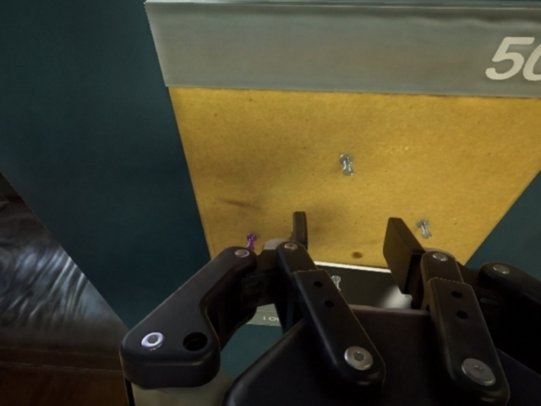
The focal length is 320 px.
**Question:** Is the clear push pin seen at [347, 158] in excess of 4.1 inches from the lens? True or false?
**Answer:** true

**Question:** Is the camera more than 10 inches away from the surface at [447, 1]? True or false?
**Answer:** false

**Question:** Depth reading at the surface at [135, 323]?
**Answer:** Roughly 18.1 inches.

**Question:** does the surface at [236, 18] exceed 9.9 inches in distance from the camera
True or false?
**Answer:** false

